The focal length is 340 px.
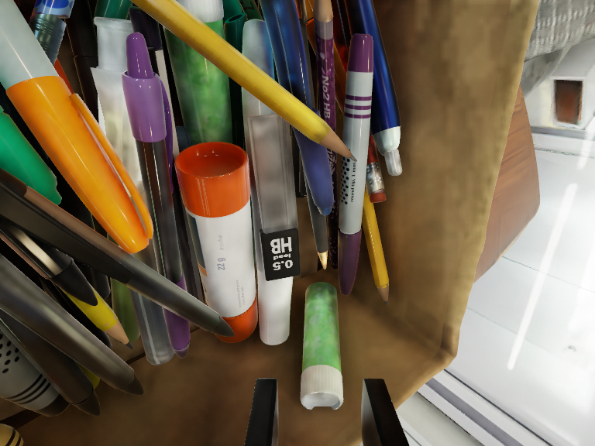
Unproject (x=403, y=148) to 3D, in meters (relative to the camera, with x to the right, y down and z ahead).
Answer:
(0.048, -0.034, 0.156)

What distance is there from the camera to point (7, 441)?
0.10m

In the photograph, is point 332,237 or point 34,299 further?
point 332,237

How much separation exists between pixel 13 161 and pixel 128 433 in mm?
120

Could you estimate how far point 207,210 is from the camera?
0.388ft

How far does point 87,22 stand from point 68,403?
0.14m

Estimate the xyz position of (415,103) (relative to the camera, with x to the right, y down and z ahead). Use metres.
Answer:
(0.050, -0.051, 0.144)

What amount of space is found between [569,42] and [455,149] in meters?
1.44

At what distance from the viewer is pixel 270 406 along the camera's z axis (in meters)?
0.10

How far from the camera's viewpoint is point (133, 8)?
0.305ft

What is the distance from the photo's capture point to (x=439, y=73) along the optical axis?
5.18 inches

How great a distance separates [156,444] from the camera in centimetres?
13.9

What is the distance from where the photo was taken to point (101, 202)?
9.3 cm

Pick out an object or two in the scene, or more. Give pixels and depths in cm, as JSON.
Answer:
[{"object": "purple pen", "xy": [139, 76], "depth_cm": 9.2}, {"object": "lead case", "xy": [276, 141], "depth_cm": 11.9}, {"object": "green cylinder", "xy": [318, 383], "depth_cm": 14.4}, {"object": "yellow pencil", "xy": [268, 87], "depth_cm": 10.0}, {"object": "dark grey pen", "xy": [70, 238], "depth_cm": 8.8}]

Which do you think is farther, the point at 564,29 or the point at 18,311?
the point at 564,29

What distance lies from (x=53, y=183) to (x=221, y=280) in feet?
0.23

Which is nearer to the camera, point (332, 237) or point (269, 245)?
point (269, 245)

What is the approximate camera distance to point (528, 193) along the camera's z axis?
444mm
